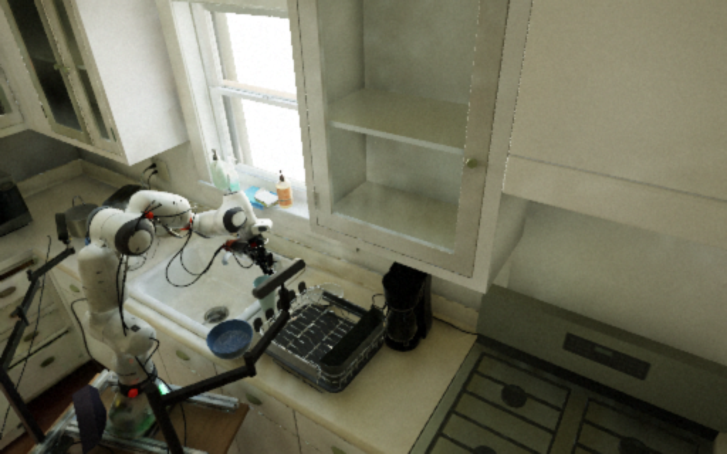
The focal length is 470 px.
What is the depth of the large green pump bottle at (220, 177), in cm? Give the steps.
True size ≈ 14.4 cm
Edge pixels: (216, 160), (224, 189)
Apparent size = √((224 - 216)² + (189 - 160)²) = 30 px
Depth = focal length · true size / apparent size = 470 · 14.4 / 30 = 225.6 cm
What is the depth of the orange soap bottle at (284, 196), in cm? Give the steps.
True size ≈ 12.5 cm
Edge pixels: (282, 181), (287, 208)
Apparent size = √((287 - 282)² + (208 - 181)²) = 27 px
Depth = focal length · true size / apparent size = 470 · 12.5 / 27 = 217.6 cm
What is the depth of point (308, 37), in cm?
123.1
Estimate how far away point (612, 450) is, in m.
1.416
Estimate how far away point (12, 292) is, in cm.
231.2
